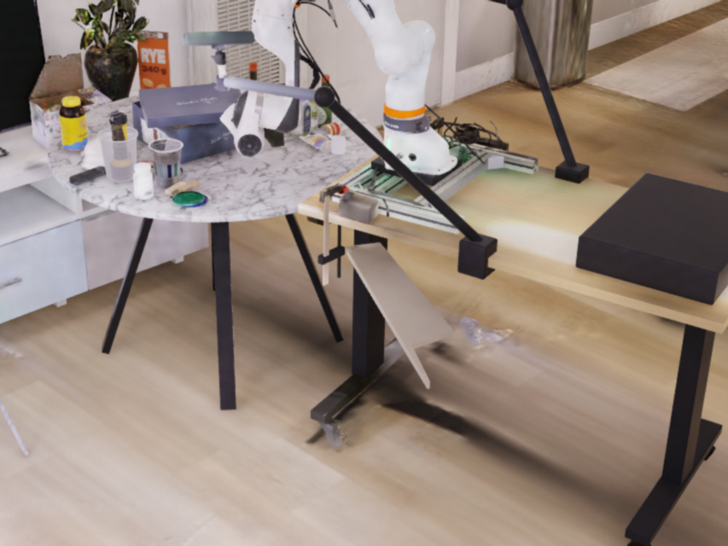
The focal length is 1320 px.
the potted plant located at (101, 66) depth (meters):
4.5
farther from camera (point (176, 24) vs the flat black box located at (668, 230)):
point (176, 24)
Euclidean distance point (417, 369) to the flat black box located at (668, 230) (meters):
0.7
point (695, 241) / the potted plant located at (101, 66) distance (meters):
2.2
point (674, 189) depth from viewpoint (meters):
3.6
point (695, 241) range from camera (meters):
3.3
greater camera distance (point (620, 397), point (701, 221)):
point (620, 397)
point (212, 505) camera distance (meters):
3.8
